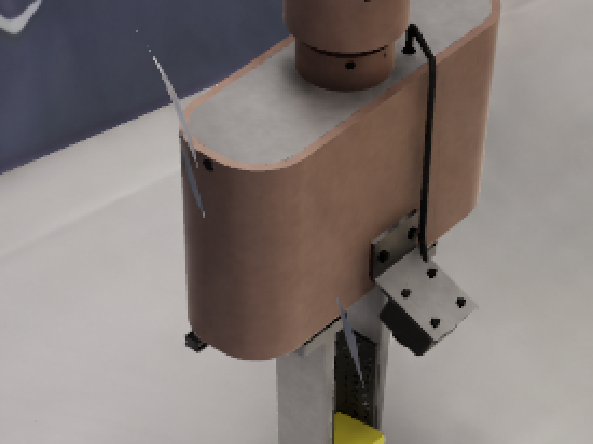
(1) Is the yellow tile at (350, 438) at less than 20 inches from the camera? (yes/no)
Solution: No
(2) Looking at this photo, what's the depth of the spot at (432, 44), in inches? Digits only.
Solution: 38.1
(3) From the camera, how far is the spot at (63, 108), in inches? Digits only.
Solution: 51.9
